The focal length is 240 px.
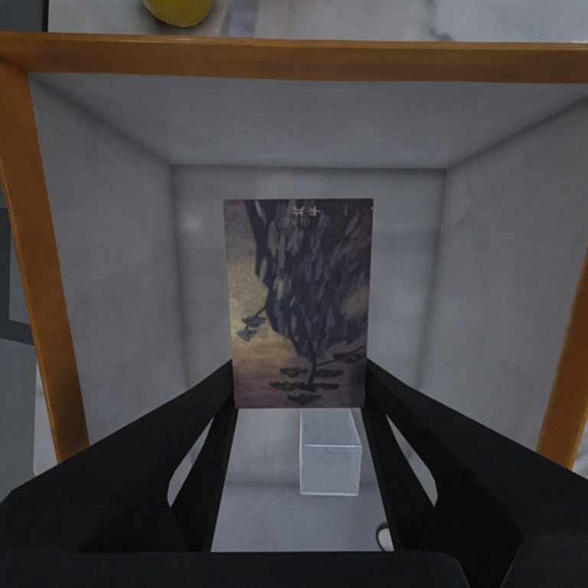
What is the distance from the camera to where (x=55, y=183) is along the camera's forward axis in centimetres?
9.3

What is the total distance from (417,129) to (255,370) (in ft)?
0.44

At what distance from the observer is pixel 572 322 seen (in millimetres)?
94

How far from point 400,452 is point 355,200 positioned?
0.296 feet

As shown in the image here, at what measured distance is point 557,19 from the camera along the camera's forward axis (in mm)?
161

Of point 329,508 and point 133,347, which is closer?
point 133,347

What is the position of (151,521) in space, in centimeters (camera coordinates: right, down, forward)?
(-2.8, 4.4, 4.8)

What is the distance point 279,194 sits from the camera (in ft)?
0.59

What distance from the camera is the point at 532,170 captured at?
111 mm

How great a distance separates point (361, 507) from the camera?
21.1 cm

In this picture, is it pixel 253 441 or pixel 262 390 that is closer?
pixel 262 390

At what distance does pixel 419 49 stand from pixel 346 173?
10.9cm

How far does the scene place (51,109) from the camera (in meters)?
0.09

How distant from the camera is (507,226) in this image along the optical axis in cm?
12.4

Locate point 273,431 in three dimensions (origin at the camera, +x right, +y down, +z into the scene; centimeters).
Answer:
(-1.8, 12.3, 21.9)

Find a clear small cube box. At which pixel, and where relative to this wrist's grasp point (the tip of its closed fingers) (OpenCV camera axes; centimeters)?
(333,437), offset (2.7, 7.2, 6.7)

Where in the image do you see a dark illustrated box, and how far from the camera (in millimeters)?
[317, 282], 91 millimeters

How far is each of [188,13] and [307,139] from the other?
0.12m
